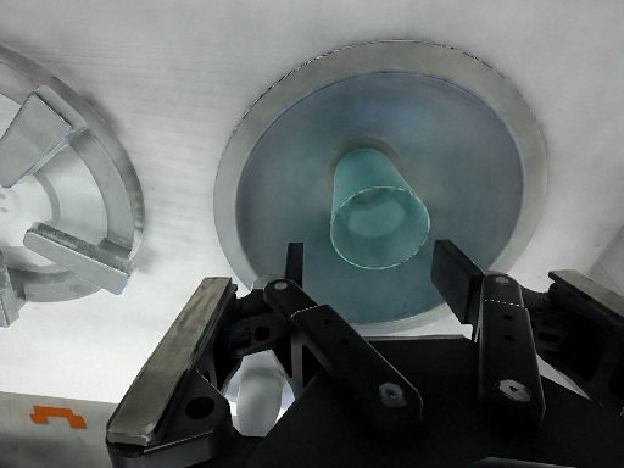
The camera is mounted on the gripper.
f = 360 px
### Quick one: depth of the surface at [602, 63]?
I'd say 5.7 in.

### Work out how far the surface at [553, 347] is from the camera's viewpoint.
Its depth is about 4.7 in.

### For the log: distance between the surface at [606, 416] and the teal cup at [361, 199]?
7.0 in or so.

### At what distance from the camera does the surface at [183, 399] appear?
That's 3.0 in.

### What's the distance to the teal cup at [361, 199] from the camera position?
Estimated at 9.5 in.

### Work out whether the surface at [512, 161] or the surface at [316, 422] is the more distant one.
Looks like the surface at [512, 161].

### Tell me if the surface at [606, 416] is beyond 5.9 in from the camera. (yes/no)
no

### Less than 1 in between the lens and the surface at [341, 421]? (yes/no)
no

